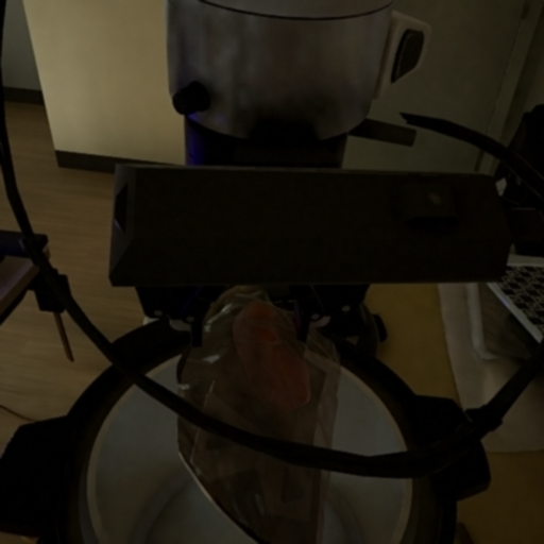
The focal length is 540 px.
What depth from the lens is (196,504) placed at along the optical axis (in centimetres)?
50.1

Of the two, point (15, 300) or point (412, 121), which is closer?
point (412, 121)

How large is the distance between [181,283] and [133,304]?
1821 mm

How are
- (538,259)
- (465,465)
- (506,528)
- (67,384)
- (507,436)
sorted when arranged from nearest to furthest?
(465,465)
(506,528)
(507,436)
(538,259)
(67,384)

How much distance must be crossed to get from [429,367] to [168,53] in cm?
63.5

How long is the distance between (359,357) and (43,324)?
1.624 m

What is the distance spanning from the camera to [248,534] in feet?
0.900

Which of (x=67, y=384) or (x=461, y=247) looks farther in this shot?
(x=67, y=384)

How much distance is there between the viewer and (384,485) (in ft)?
1.356

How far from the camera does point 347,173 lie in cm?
18.4

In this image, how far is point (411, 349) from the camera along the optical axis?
2.542 feet

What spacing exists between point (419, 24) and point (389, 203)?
11.4 centimetres

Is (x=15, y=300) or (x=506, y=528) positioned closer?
(x=506, y=528)

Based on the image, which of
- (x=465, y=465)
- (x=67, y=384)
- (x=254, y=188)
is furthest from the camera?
(x=67, y=384)

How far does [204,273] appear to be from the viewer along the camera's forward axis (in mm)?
170

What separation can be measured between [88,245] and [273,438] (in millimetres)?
2066

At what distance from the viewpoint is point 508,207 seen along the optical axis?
0.672ft

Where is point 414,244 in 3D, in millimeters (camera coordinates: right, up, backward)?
(47, 9, -177)

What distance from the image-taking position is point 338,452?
279mm

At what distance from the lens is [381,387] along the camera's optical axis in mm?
436

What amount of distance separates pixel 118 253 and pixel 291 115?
8.1cm

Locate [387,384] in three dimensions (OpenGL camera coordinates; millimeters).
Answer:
(92, -90, -433)

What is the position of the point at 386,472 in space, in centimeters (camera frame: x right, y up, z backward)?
(5.8, -10.1, -27.2)
